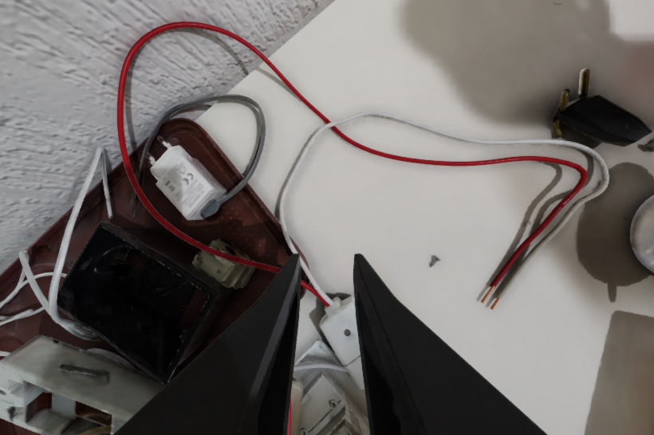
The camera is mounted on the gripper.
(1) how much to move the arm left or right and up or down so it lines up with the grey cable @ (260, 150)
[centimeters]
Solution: 5.2 cm to the left and 0.9 cm up
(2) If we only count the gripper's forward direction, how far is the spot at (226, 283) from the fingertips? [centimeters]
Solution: roughly 4.4 cm
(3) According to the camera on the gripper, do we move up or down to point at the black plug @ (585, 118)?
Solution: up
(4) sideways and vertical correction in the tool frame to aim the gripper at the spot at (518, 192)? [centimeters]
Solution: 13.9 cm to the right and 1.0 cm down
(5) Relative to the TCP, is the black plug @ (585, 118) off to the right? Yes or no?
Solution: yes
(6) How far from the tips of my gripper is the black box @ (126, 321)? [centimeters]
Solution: roughly 17.4 cm
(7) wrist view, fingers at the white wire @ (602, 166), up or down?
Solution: up
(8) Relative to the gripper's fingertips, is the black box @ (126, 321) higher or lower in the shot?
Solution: lower
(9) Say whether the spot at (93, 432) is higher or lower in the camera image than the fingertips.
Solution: lower
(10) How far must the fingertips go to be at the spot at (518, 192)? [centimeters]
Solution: roughly 16.0 cm
